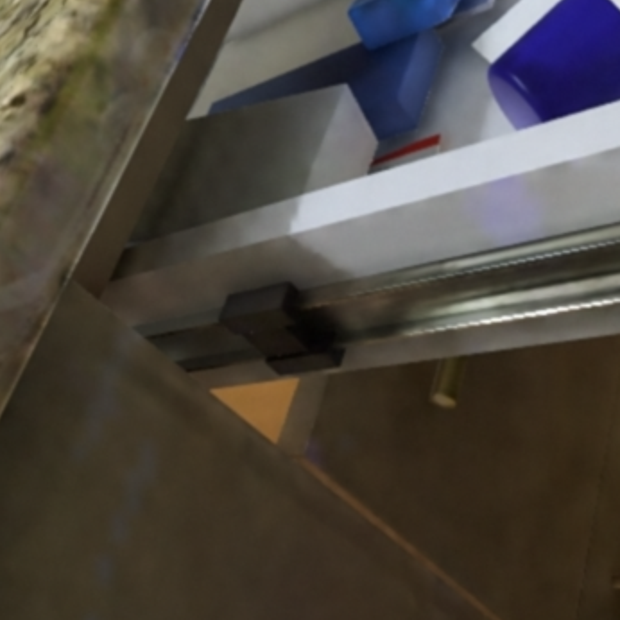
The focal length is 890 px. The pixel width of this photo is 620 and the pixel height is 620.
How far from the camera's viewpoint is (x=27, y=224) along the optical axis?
0.234 m

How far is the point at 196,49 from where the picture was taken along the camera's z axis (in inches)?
14.62

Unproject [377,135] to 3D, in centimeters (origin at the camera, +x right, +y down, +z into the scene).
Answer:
(2.7, -6.7, 36.6)

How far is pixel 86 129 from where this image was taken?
0.254 m

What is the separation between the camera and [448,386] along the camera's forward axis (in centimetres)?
37.6

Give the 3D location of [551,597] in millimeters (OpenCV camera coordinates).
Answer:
(143, 170, 498)

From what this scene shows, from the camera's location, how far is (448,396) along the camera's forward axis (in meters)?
0.373

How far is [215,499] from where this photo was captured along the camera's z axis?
1.021ft

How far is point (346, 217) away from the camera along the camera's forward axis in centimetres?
25.7

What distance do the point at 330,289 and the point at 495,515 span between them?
0.232m

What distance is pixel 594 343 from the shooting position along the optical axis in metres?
0.591

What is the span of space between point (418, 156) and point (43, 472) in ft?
0.582

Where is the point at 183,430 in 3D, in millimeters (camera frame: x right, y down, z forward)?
(-43, 42, 306)

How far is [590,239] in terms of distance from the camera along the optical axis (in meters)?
0.227
